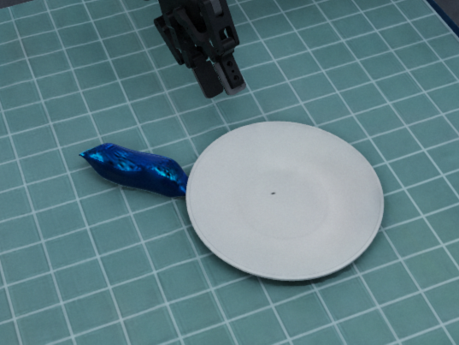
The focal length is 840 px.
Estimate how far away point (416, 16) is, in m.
1.07
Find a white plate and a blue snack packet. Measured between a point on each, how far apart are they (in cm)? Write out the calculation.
White plate: at (268, 187), depth ≈ 89.8 cm
Blue snack packet: at (162, 175), depth ≈ 87.1 cm
Difference in the image plane ≈ 11.4 cm
Depth difference = 89.8 − 87.1 = 2.7 cm
Straight-line distance = √(difference in the image plane² + depth difference²) = √(11.4² + 2.7²) = 11.7 cm
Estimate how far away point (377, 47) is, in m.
1.04
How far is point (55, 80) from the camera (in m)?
1.01
